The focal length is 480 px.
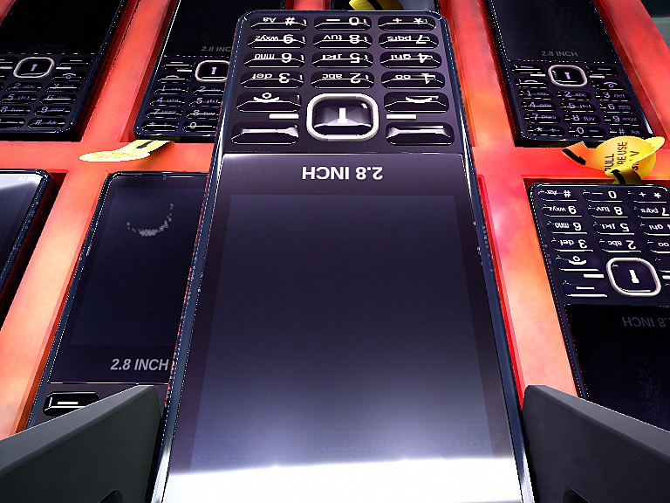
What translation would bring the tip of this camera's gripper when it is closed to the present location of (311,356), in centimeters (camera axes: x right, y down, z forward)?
(-0.5, -0.9, 0.3)

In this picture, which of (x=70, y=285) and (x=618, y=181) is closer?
(x=70, y=285)

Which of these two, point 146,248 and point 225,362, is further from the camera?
point 146,248

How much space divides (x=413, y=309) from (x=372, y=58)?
0.065 meters

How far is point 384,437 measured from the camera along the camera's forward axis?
7.0 centimetres

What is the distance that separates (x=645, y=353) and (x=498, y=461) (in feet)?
0.329

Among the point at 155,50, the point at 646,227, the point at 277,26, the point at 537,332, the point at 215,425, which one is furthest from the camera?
the point at 155,50

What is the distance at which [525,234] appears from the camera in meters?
0.165

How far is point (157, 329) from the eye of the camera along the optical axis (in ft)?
0.468

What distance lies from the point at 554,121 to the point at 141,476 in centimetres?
19.1

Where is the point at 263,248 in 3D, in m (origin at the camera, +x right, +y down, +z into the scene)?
(-0.013, -0.001, 0.087)

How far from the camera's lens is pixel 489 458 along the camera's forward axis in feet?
0.226

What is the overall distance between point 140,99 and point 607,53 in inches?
8.24

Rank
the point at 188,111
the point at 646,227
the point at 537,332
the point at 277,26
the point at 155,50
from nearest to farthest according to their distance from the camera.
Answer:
the point at 277,26
the point at 537,332
the point at 646,227
the point at 188,111
the point at 155,50

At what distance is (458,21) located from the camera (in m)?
0.231

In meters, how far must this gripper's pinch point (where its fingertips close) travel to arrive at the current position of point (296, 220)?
0.037

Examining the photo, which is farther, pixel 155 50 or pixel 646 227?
pixel 155 50

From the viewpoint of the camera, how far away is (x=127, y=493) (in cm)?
6.2

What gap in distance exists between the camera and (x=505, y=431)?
0.071 m

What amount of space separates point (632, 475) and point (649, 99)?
20.6cm

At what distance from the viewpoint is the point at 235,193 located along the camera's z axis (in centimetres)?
9.4

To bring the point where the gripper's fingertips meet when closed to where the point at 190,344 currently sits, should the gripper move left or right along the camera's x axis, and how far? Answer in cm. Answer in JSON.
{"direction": "left", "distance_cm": 2.4}

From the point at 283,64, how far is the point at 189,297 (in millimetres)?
62

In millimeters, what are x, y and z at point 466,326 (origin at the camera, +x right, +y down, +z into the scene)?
(22, 12, 79)

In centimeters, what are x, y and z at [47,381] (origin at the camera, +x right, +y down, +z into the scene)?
(-8.0, 3.6, 13.5)

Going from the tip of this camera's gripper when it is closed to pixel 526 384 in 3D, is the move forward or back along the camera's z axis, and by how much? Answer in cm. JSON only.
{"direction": "forward", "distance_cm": 6.3}

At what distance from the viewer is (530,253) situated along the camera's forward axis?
16.0 cm
